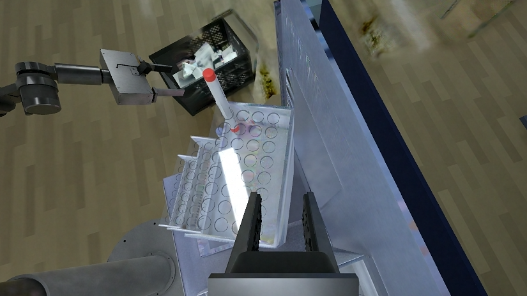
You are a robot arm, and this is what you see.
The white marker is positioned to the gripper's left.
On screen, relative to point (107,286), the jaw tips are higher.
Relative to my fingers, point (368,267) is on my right.
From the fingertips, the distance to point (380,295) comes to 12.7 cm.
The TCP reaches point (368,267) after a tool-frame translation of 7.6 cm right, 7.9 cm down and 2.3 cm forward.
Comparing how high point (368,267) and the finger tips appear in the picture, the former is lower.
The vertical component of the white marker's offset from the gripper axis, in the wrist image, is 4.9 cm up.
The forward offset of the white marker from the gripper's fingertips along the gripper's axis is 11.0 cm.
